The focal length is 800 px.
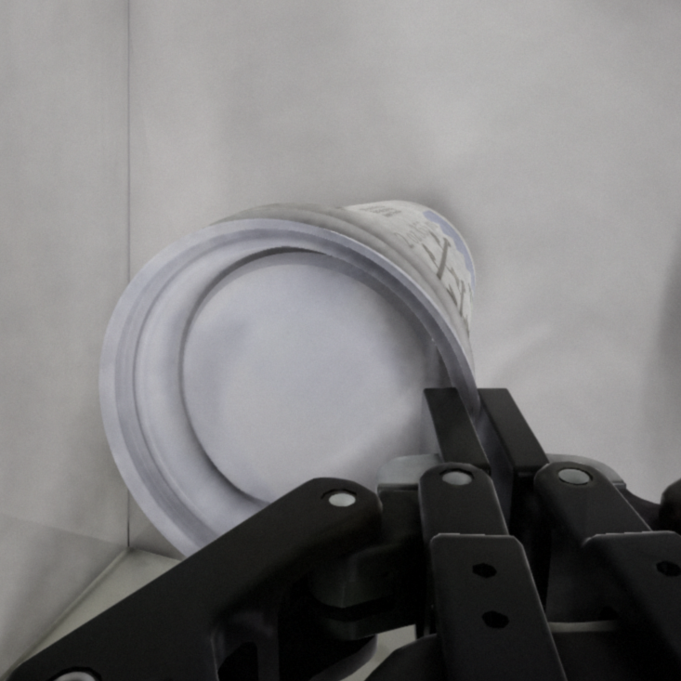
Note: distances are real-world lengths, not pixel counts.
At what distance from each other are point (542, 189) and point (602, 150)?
0.95 inches

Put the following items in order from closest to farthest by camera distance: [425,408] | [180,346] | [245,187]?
[425,408]
[180,346]
[245,187]

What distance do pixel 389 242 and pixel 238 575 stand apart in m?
0.110

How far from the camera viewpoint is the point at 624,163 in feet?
0.915

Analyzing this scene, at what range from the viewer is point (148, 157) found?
0.331 meters

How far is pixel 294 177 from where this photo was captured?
0.315 meters

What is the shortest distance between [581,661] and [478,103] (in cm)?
23.2

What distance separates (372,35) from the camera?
11.45 inches

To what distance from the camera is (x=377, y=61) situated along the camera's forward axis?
293 mm

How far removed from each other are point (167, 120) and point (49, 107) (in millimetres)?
55

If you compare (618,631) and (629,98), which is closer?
(618,631)

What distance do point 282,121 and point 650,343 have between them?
0.530 ft

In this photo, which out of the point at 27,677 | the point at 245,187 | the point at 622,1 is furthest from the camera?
the point at 245,187

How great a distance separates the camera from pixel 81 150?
0.301 metres

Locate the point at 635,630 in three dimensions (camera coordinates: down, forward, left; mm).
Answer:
(33, 91, -33)

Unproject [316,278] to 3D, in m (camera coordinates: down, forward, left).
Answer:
(-0.014, 0.182, 0.005)

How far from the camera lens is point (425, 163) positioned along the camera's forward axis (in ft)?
0.980

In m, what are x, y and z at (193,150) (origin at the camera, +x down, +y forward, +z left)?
(-0.077, 0.324, 0.059)

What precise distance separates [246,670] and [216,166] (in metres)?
0.249

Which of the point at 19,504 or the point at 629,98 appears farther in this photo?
the point at 19,504

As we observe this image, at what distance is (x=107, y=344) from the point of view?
0.613ft

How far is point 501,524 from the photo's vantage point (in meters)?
0.111

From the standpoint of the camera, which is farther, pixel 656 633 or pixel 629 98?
pixel 629 98
